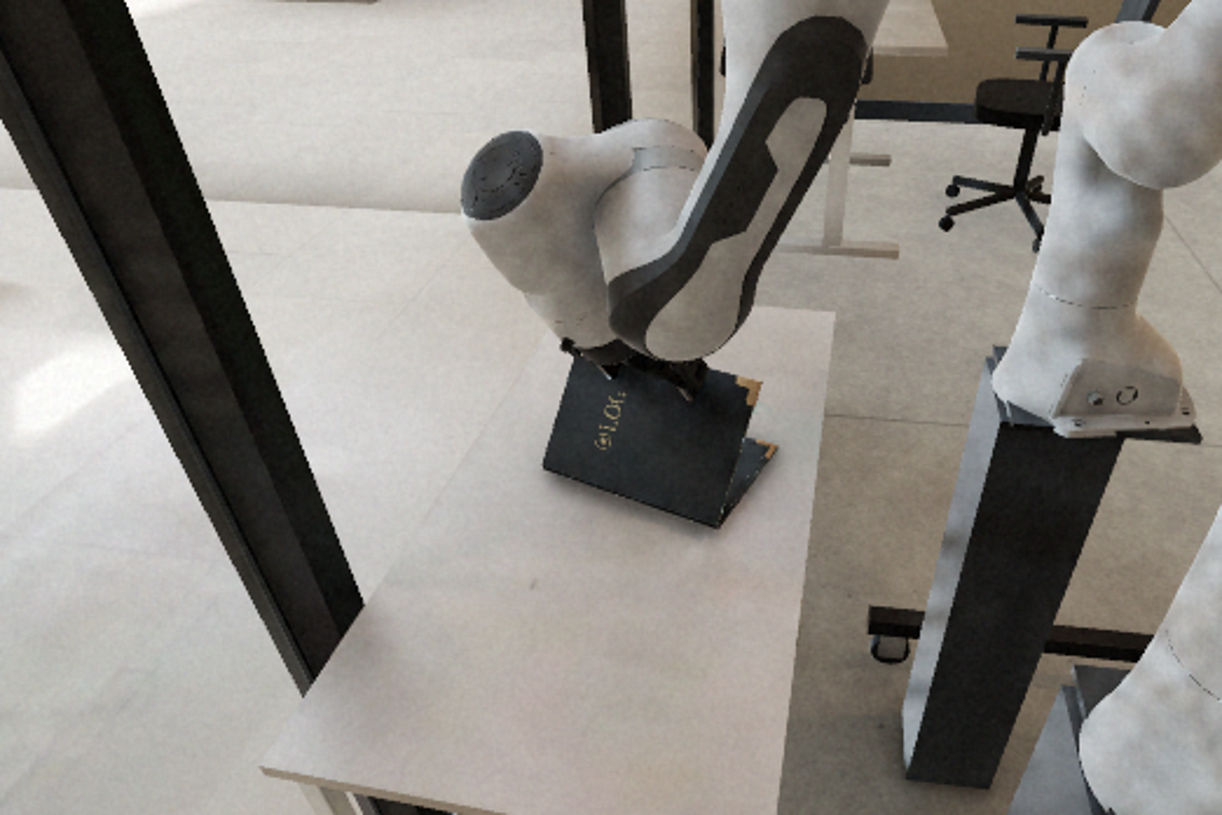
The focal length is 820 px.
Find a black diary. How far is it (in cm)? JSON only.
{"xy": [614, 425], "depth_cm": 86.7}
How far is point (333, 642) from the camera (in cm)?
83.6
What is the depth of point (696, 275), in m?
0.513
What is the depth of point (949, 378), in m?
2.401
